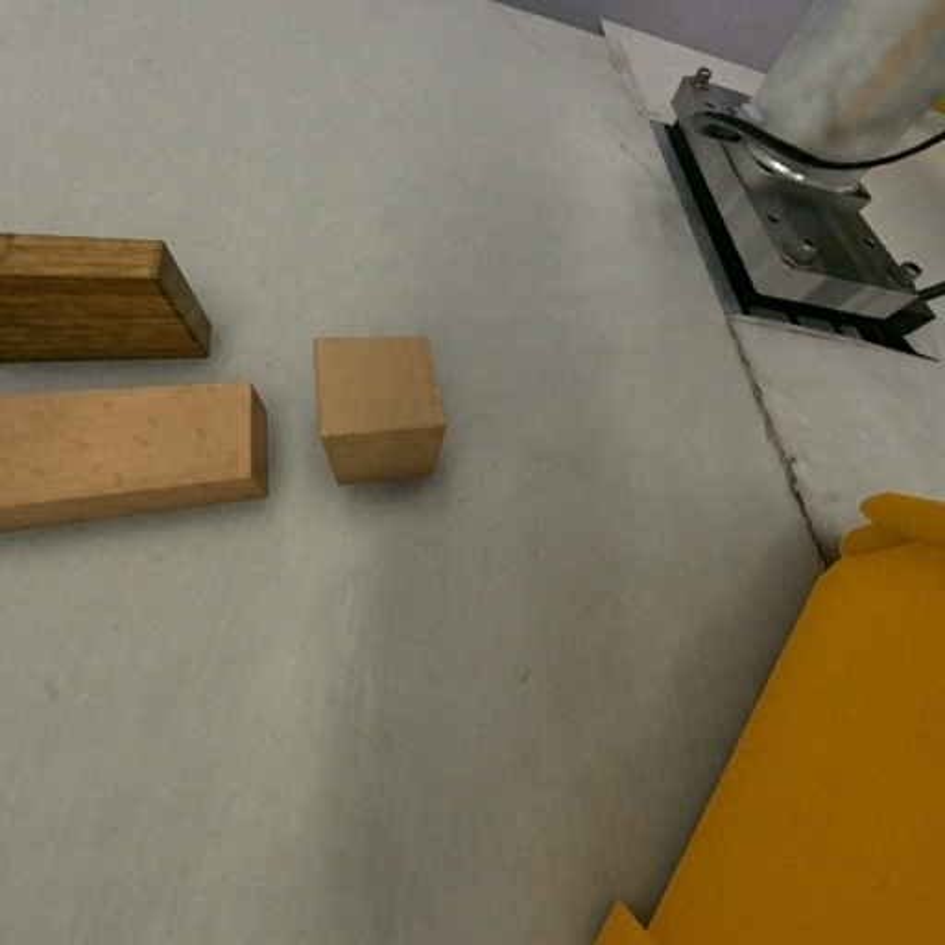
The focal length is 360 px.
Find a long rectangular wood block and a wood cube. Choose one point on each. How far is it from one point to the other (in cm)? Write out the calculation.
Long rectangular wood block: pixel (211, 449), depth ≈ 9.0 cm
Wood cube: pixel (397, 405), depth ≈ 8.9 cm
Difference across the image ≈ 4.8 cm
Depth difference = 9.0 − 8.9 = 0.1 cm
Straight-line distance = √(difference across the image² + depth difference²) = √(4.8² + 0.1²) = 4.8 cm
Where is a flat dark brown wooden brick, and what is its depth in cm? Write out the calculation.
Position in the image: (56, 322)
Opposite edges: (106, 238), (106, 359)
Size in the image = 359 − 238 = 121 px
True size ≈ 3.5 cm
Depth = focal length × true size / size in the image = 360 × 3.5 / 121 = 10.4 cm
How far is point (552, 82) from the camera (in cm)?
26.9
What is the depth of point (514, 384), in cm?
13.9
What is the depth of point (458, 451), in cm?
12.2
